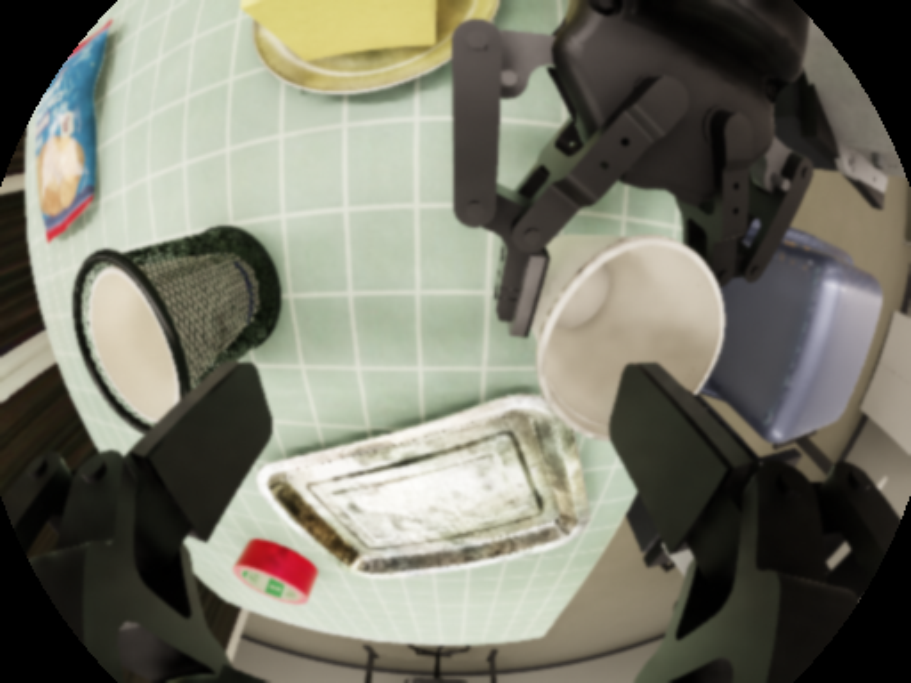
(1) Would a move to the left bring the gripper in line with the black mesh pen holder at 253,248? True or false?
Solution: True
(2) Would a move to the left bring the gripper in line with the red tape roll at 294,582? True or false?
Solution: True
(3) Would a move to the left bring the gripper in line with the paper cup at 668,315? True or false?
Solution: False
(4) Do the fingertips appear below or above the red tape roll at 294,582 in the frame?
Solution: Above
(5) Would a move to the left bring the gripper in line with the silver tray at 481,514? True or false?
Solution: False
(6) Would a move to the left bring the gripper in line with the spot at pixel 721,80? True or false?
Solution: False
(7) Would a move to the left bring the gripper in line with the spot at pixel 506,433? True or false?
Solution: False
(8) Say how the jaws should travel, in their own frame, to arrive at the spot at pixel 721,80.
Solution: Right 0.081 m, up 0.089 m, forward 0.011 m
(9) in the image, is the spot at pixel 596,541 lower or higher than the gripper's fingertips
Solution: Lower
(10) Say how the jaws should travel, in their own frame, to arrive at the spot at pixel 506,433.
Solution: Right 0.039 m, down 0.104 m, forward 0.110 m
